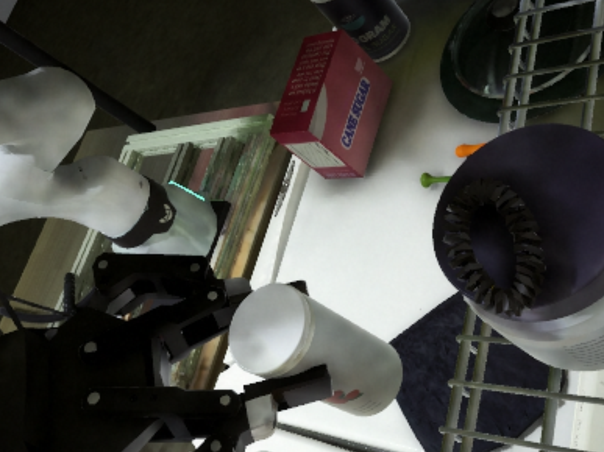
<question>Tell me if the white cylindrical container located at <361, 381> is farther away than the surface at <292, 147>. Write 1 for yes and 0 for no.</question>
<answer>0</answer>
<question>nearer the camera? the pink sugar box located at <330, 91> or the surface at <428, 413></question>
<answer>The surface at <428, 413></answer>
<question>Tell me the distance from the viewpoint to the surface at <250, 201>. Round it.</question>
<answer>49 inches</answer>
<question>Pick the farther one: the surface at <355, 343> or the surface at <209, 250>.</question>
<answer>The surface at <209, 250></answer>
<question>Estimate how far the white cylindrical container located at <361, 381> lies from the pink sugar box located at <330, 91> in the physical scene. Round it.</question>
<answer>23 inches</answer>
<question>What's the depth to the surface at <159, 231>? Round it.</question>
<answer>45 inches</answer>
